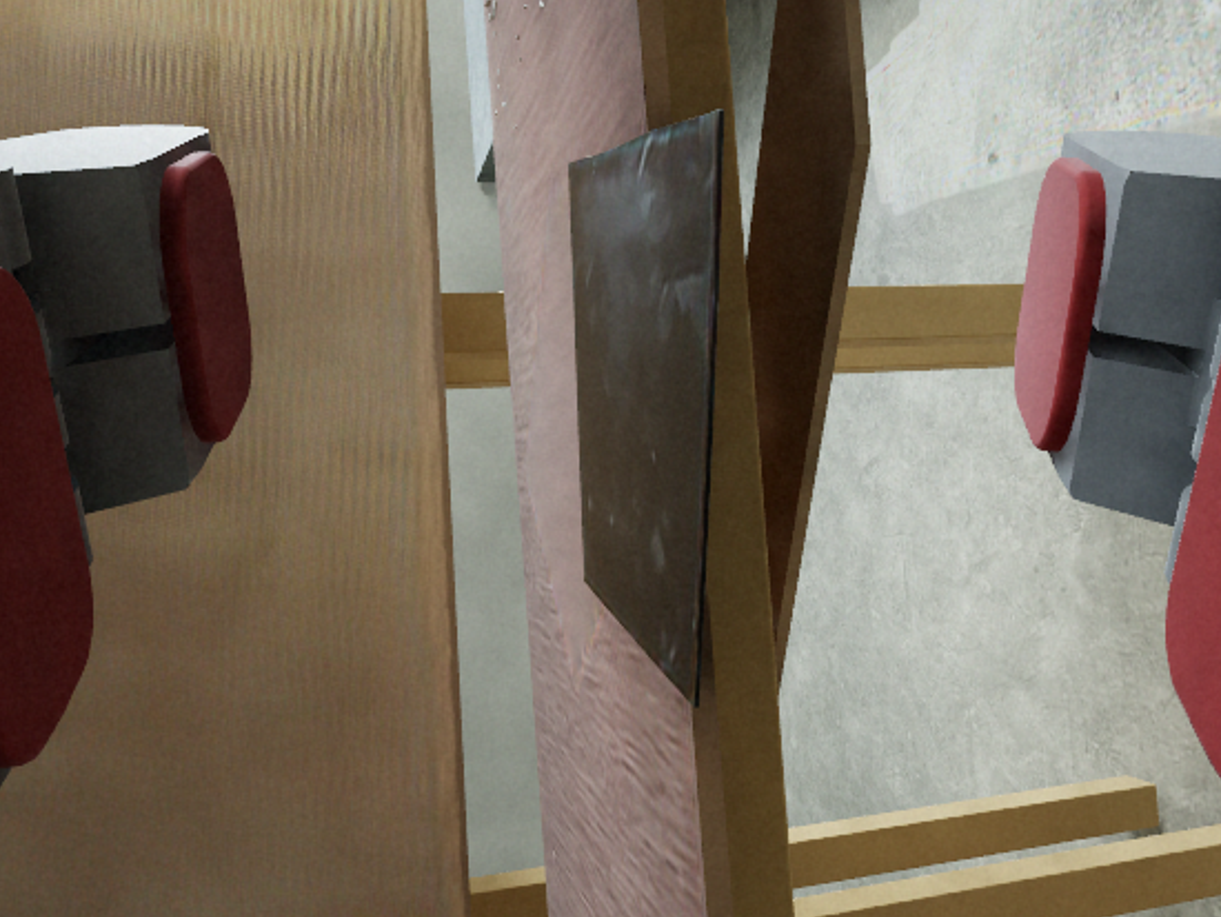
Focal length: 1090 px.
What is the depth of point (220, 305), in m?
0.126
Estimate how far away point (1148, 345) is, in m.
0.114
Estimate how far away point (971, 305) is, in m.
0.918
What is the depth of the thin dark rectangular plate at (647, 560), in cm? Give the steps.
Actual size ~ 10.0 cm
Edges: (646, 133), (646, 652)
Size in the image = 652 - 133 = 519 px
Depth = focal length * actual size / size in the image = 1090 * 10.0 / 519 = 21.0 cm
